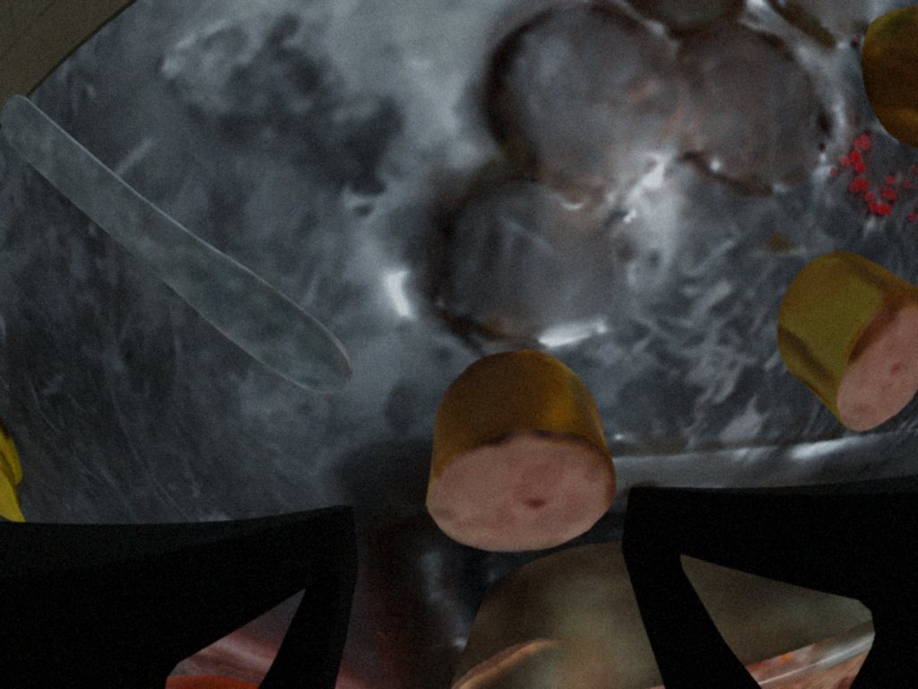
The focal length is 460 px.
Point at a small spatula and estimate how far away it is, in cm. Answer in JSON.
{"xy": [231, 296], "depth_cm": 10.1}
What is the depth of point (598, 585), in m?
0.110
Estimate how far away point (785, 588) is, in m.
0.095
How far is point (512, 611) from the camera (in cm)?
11.5
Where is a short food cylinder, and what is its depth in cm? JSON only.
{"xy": [486, 463], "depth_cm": 8.0}
